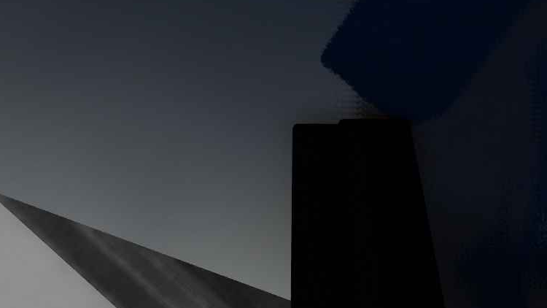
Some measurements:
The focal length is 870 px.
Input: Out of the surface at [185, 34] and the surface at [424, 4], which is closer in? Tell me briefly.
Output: It's the surface at [424, 4].
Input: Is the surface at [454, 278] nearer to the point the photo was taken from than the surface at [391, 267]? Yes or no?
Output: No.
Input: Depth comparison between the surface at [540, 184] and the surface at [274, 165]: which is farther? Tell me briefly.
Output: The surface at [274, 165] is the farther one.
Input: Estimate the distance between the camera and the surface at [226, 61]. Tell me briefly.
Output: The camera is 3.5 in from the surface at [226, 61].
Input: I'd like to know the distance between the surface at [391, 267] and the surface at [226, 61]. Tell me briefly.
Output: ~1.2 in
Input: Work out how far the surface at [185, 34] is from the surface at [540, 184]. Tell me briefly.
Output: Around 1.5 in, point to point.
